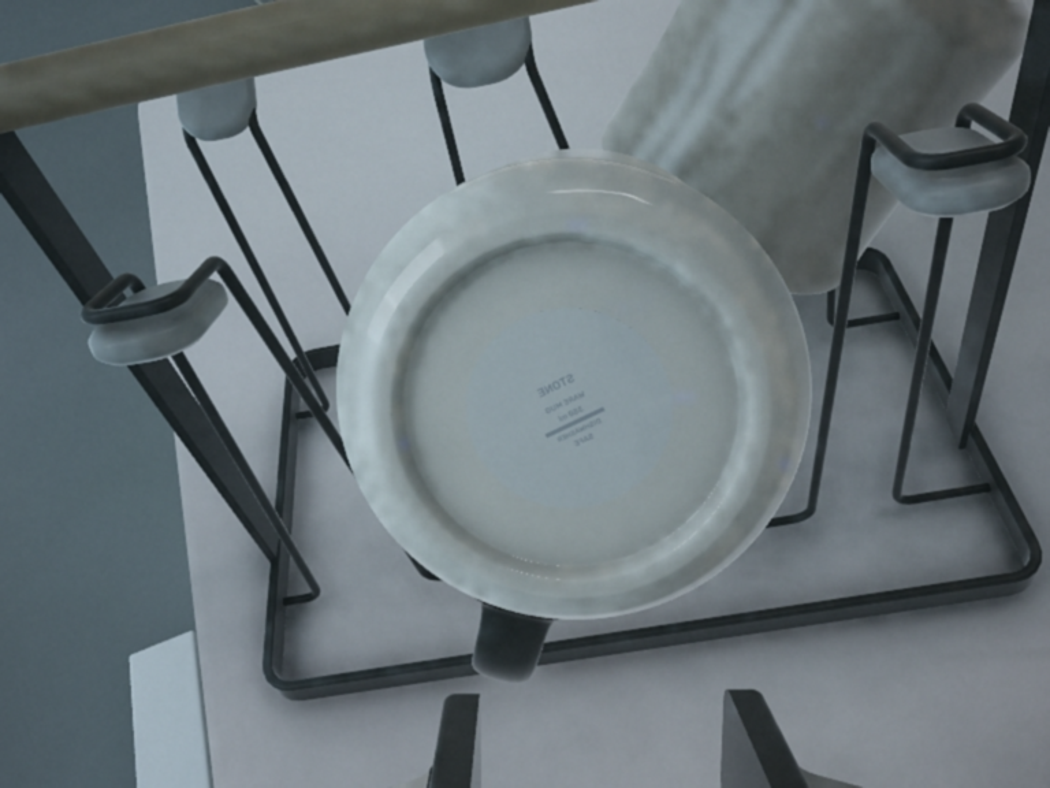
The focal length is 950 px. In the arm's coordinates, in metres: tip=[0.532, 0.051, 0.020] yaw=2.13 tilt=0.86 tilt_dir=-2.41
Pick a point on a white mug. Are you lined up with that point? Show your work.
White mug: at (486, 420)
Where the gripper would land, going straight down: below the picture
Gap right in the picture ~ -0.014 m
Gap up in the picture ~ 0.044 m
Picture right, in the arm's axes = (cos(yaw), sin(yaw)) = (cos(2.13), sin(2.13)) = (-0.531, 0.848)
Picture up, in the arm's axes = (-sin(yaw), cos(yaw)) = (-0.848, -0.531)
Move = gap right * picture right + gap up * picture up = -0.014 * (-0.531, 0.848) + 0.044 * (-0.848, -0.531) = (-0.030, -0.035) m
Goal = tip + move = (0.532, 0.051) + (-0.030, -0.035) = (0.502, 0.016) m
Distance to move = sqrt((-0.030)**2 + (-0.035)**2) = 0.046 m
Lined up (within 0.02 m)? 0.046 >= 0.02, so no
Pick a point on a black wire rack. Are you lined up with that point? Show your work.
Black wire rack: at (136, 334)
Where the gripper would land, going straight down: below the picture
Gap right in the picture ~ -0.078 m
Gap up in the picture ~ 0.060 m
Picture right, in the arm's axes = (cos(yaw), sin(yaw)) = (cos(2.13), sin(2.13)) = (-0.531, 0.848)
Picture up, in the arm's axes = (-sin(yaw), cos(yaw)) = (-0.848, -0.531)
Move = gap right * picture right + gap up * picture up = -0.078 * (-0.531, 0.848) + 0.060 * (-0.848, -0.531) = (-0.009, -0.098) m
Goal = tip + move = (0.532, 0.051) + (-0.009, -0.098) = (0.523, -0.047) m
Distance to move = sqrt((-0.009)**2 + (-0.098)**2) = 0.098 m
Lined up (within 0.02 m)? 0.098 >= 0.02, so no
